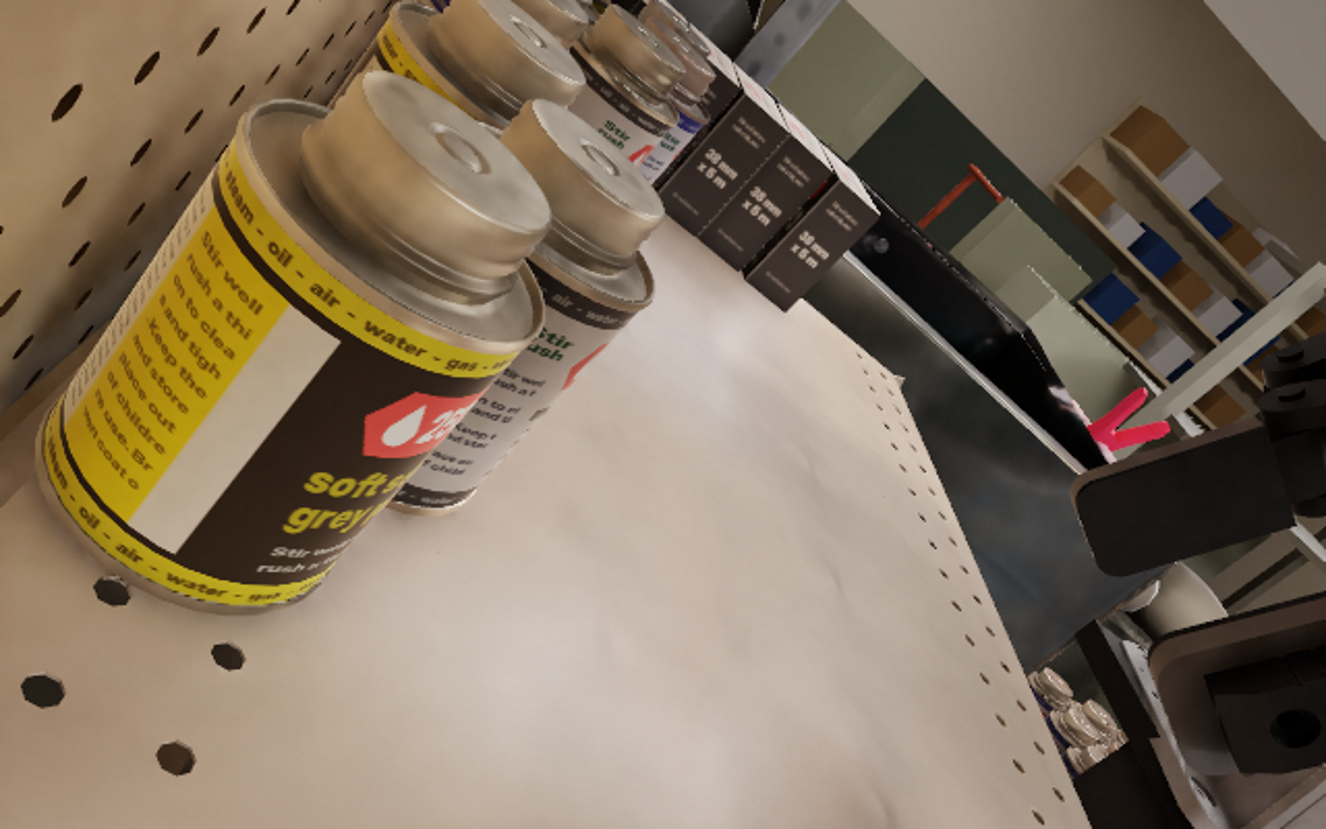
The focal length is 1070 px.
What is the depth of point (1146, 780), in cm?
56.7
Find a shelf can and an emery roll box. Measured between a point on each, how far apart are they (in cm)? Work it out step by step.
Shelf can: pixel (324, 382), depth ≈ 18.1 cm
Emery roll box: pixel (842, 191), depth ≈ 66.7 cm
Offset across the image ≈ 21.6 cm
Depth offset = 66.7 − 18.1 = 48.6 cm
Distance = √(offset across the image² + depth offset²) = √(21.6² + 48.6²) = 53.2 cm
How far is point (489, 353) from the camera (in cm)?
19.0
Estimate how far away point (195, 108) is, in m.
0.214
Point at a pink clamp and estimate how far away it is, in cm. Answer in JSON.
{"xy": [1119, 411], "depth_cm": 108.9}
